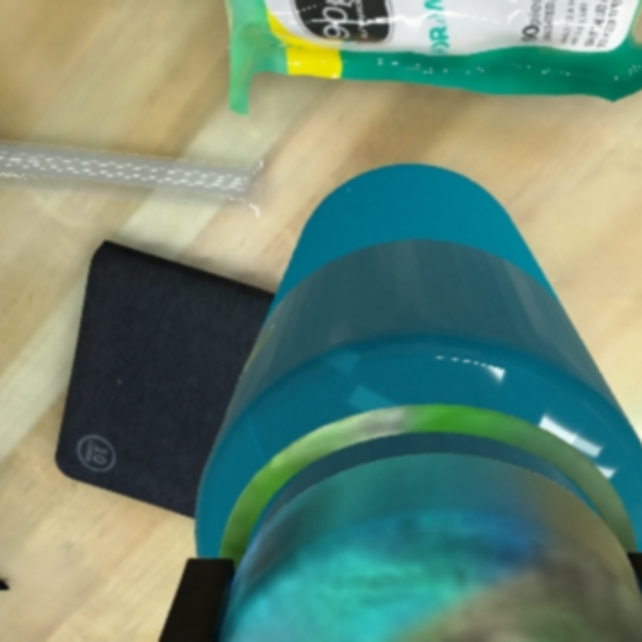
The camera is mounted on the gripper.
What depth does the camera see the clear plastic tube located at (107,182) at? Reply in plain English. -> It's 330 mm away.
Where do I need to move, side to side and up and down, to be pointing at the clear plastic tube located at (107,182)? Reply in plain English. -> 123 mm to the left and 28 mm up, then it's aligned.
